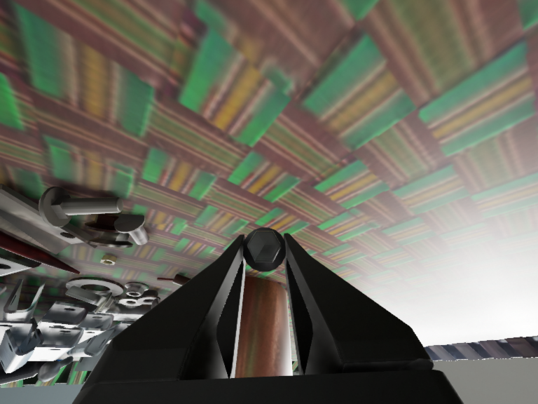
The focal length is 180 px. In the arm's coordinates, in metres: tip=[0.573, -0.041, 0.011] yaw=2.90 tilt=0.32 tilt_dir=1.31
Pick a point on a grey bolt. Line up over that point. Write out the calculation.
Grey bolt: at (139, 237)
Spot straight below the gripper: (264, 209)
Gap right in the picture ≈ -0.098 m
Gap up in the picture ≈ -0.024 m
Picture right, in the arm's axes = (cos(yaw), sin(yaw)) = (cos(2.90), sin(2.90)) = (-0.971, 0.239)
Picture up, in the arm's axes = (-sin(yaw), cos(yaw)) = (-0.239, -0.971)
Move = gap right * picture right + gap up * picture up = -0.098 * (-0.971, 0.239) + (-0.024) * (-0.239, -0.971) = (0.101, 0.000) m
Target = tip + move = (0.573, -0.041) + (0.101, 0.000) = (0.674, -0.041) m
Distance to move = sqrt(0.101^2 + 0.000^2) = 0.101 m
Already lined up (within 0.02 m)? 0.101 >= 0.02, so no
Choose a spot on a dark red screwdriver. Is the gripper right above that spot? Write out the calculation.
Dark red screwdriver: at (22, 247)
Spot straight below the gripper: (264, 209)
Gap right in the picture ≈ -0.195 m
Gap up in the picture ≈ -0.033 m
Picture right, in the arm's axes = (cos(yaw), sin(yaw)) = (cos(2.90), sin(2.90)) = (-0.971, 0.239)
Picture up, in the arm's axes = (-sin(yaw), cos(yaw)) = (-0.239, -0.971)
Move = gap right * picture right + gap up * picture up = -0.195 * (-0.971, 0.239) + (-0.033) * (-0.239, -0.971) = (0.197, -0.015) m
Target = tip + move = (0.573, -0.041) + (0.197, -0.015) = (0.770, -0.056) m
Distance to move = sqrt(0.197^2 + (-0.015)^2) = 0.198 m
Lined up (within 0.02 m)? 0.198 >= 0.02, so no
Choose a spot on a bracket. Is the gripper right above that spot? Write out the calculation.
Bracket: at (8, 344)
Spot straight below the gripper: (264, 209)
Gap right in the picture ≈ -0.274 m
Gap up in the picture ≈ -0.145 m
Picture right, in the arm's axes = (cos(yaw), sin(yaw)) = (cos(2.90), sin(2.90)) = (-0.971, 0.239)
Picture up, in the arm's axes = (-sin(yaw), cos(yaw)) = (-0.239, -0.971)
Move = gap right * picture right + gap up * picture up = -0.274 * (-0.971, 0.239) + (-0.145) * (-0.239, -0.971) = (0.301, 0.075) m
Target = tip + move = (0.573, -0.041) + (0.301, 0.075) = (0.874, 0.034) m
Distance to move = sqrt(0.301^2 + 0.075^2) = 0.310 m
Lined up (within 0.02 m)? 0.310 >= 0.02, so no
